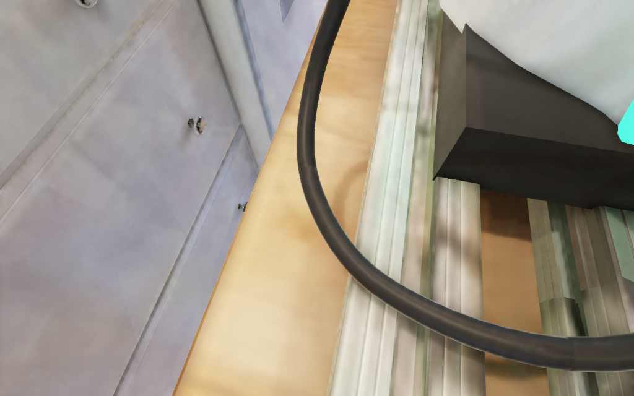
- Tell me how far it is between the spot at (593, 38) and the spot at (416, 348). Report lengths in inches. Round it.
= 4
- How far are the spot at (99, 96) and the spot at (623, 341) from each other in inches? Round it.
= 16
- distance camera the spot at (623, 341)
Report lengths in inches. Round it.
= 2
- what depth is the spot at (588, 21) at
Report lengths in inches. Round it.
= 3
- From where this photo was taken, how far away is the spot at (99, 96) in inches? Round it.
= 13
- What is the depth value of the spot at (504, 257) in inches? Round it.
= 5
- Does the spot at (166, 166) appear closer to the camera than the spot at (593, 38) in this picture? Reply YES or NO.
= NO
